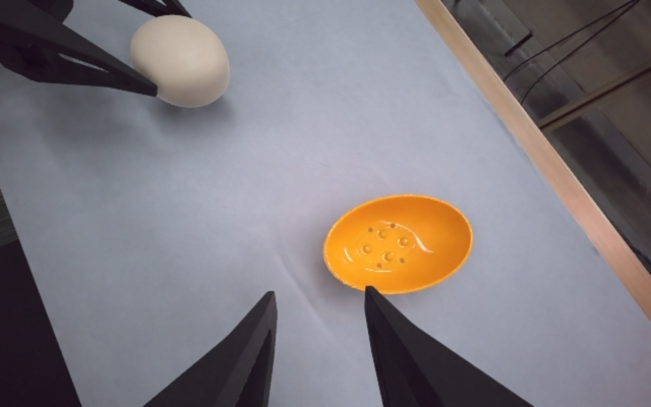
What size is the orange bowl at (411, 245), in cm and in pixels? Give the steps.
True span ≈ 12.6 cm
Edges: (323, 244), (471, 244)
Apparent span = 471 − 323 = 148 px
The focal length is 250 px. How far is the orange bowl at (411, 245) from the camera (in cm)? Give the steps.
Depth = focal length × true span / apparent span = 250 × 12.6 / 148 = 21.3 cm
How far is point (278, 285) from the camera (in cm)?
22.1
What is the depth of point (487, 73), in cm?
38.1
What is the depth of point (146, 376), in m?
0.187
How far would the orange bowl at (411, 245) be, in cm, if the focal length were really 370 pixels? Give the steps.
Depth = focal length × true span / apparent span = 370 × 12.6 / 148 = 31.5 cm
